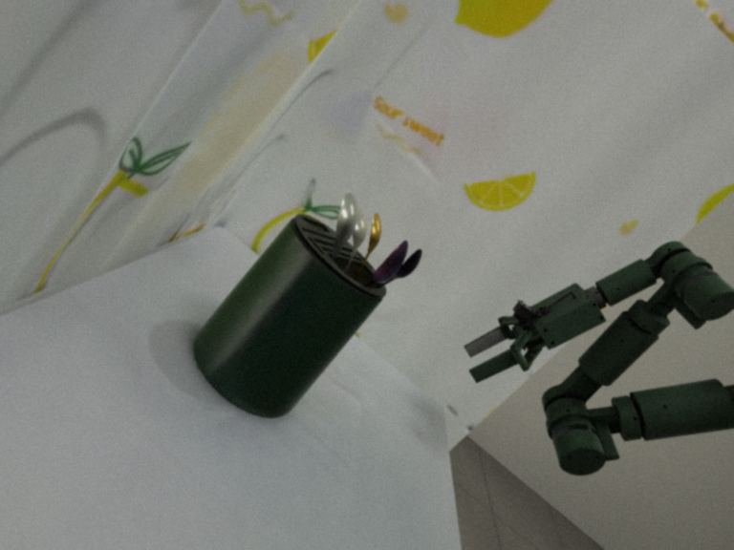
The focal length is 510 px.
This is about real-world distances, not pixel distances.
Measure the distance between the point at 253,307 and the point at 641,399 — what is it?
620 millimetres

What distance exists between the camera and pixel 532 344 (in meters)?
0.781

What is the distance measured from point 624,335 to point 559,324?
0.106 metres

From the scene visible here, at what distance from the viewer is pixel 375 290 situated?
1.953 ft

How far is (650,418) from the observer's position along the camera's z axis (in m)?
0.774

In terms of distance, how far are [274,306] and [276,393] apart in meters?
0.109

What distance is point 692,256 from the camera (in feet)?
2.363

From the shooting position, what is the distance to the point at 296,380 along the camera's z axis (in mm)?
597

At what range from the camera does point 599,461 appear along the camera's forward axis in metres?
0.774

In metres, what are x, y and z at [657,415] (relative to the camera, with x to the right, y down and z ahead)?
(0.443, 0.215, 0.772)

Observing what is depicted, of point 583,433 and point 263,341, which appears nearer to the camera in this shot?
point 263,341

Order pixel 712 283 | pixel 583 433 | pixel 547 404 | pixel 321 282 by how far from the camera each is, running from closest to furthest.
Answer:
pixel 321 282 → pixel 712 283 → pixel 583 433 → pixel 547 404

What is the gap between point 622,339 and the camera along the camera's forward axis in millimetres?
771

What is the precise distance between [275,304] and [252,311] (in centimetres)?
3.1

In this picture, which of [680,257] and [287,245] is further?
[680,257]

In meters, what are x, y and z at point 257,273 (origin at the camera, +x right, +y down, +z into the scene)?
(-0.126, -0.002, 0.584)

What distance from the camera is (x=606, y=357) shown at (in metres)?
0.790
